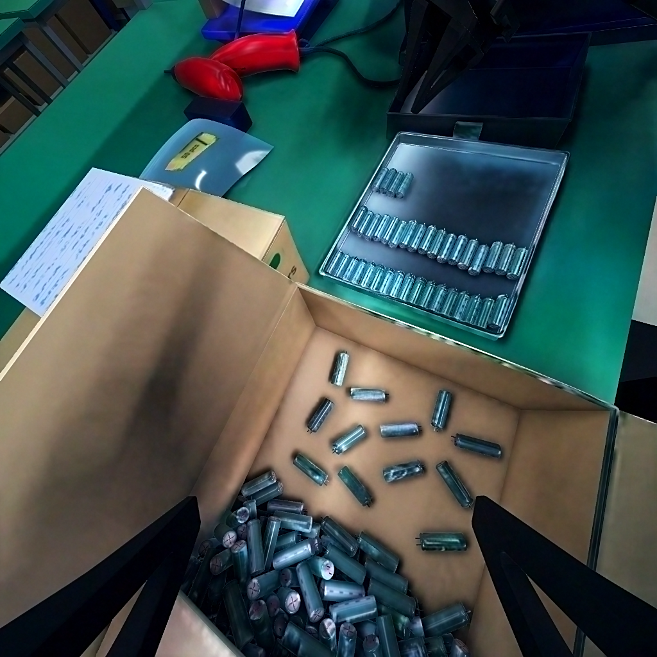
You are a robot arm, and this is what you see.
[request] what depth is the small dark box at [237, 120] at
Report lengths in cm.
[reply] 52.0 centimetres.
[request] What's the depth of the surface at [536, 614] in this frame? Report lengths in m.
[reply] 0.069 metres.
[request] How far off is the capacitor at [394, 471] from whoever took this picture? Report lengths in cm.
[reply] 26.8 centimetres.
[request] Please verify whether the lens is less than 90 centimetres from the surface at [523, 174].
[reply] Yes.
